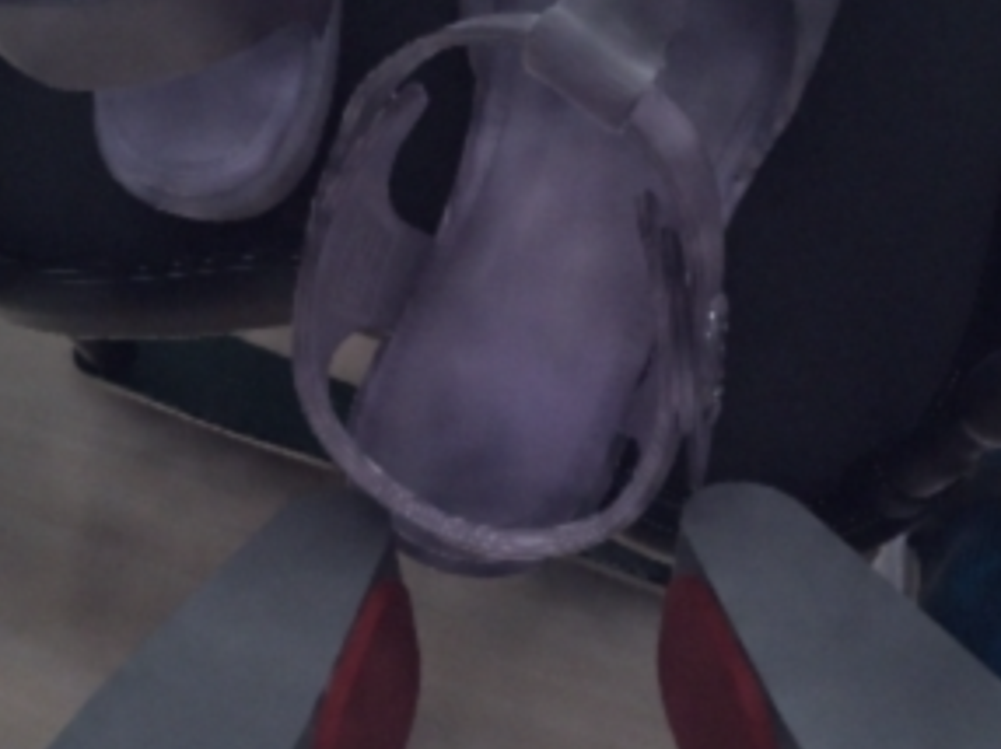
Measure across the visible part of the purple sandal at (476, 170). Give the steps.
Physical size ≈ 5.6 cm
Endpoints: (339, 130), (723, 244)
Size in the image = sqrt((723 - 339)^2 + (244 - 130)^2) = 401 px
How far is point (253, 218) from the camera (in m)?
0.17
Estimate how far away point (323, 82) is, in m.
0.15
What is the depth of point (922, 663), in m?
0.08
